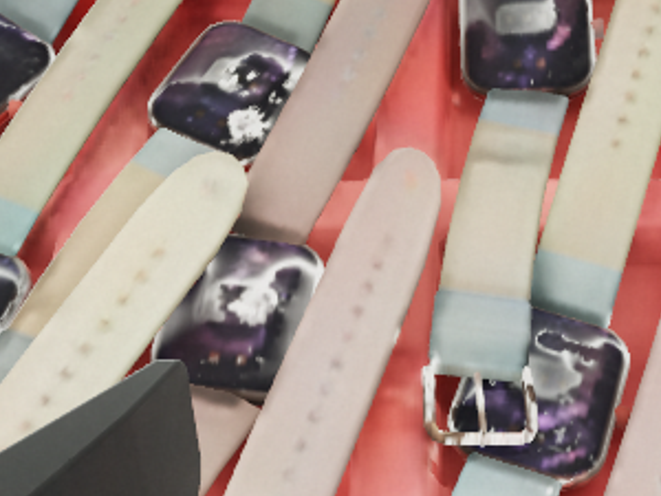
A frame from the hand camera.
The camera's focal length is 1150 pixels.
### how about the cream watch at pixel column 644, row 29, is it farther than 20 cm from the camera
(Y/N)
Y

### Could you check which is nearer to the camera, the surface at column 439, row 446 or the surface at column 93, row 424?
surface at column 93, row 424

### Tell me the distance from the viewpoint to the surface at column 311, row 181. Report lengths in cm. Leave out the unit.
28.2

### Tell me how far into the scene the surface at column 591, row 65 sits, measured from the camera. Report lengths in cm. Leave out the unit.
29.4

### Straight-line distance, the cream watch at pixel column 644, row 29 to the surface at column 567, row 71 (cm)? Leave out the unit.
2.2

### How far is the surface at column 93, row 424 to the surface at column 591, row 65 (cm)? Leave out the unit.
22.8

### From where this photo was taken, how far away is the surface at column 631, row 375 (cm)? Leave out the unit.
26.2

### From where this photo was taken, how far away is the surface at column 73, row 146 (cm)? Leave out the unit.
29.0

